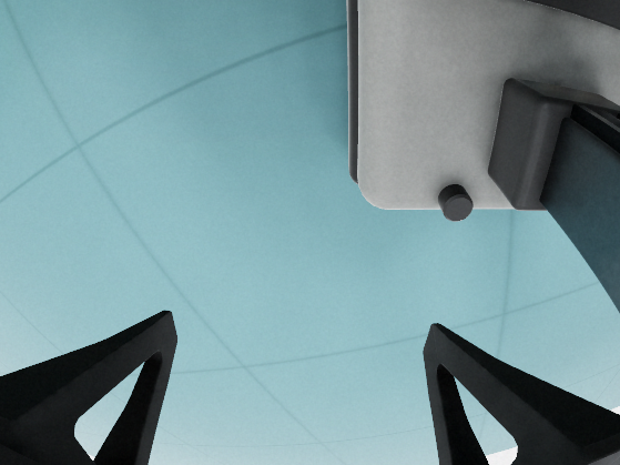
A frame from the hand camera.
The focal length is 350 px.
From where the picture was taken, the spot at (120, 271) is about seven hundred ninety-seven millimetres away.
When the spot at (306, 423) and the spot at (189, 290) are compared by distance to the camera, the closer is the spot at (189, 290).
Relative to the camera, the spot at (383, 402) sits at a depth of one thousand one hundred eighty-five millimetres.
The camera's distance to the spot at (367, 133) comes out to three hundred eighty-nine millimetres.
